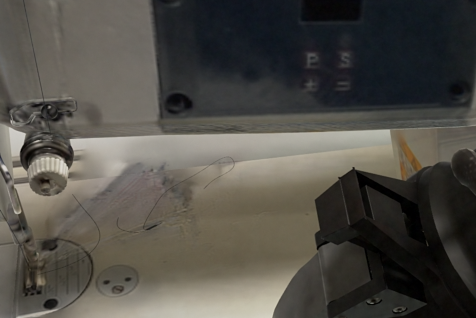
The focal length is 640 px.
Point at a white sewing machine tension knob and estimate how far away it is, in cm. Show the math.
Location: (58, 169)
Endpoints: (47, 157), (47, 196)
Apparent size = 196 − 157 = 39 px
Real size ≈ 1.8 cm
Depth = focal length × real size ÷ apparent size = 640 × 1.8 ÷ 39 = 29.5 cm
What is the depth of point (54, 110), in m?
0.281
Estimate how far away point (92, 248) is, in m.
0.422
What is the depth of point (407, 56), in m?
0.303
